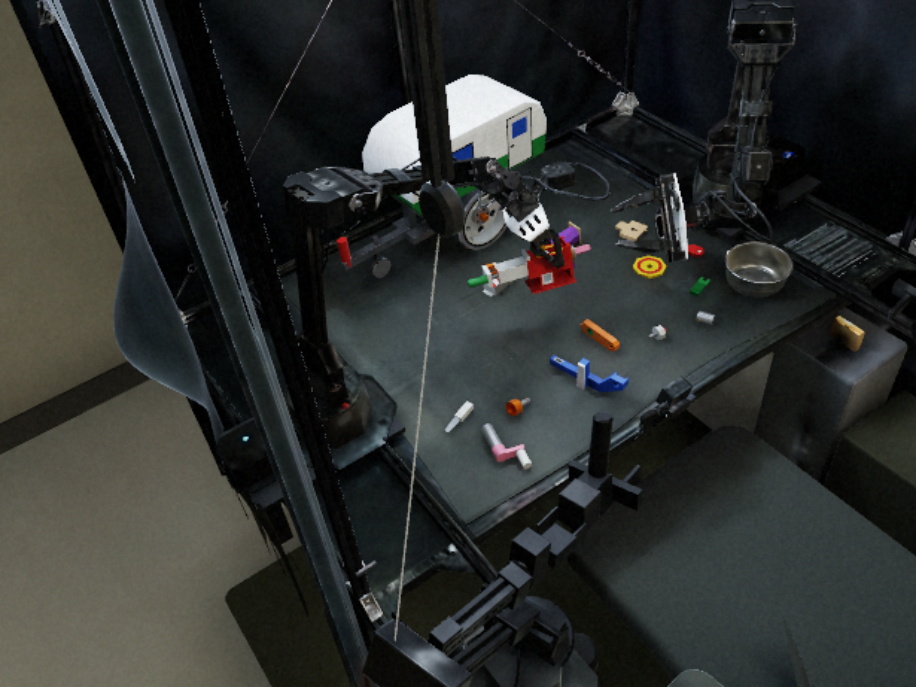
Judging by eye, the metal bowl @ (761, 266) is one hundred sixty-one centimetres from the camera.
A grasp on the metal bowl @ (761, 266) requires a jaw opening of about twelve centimetres.
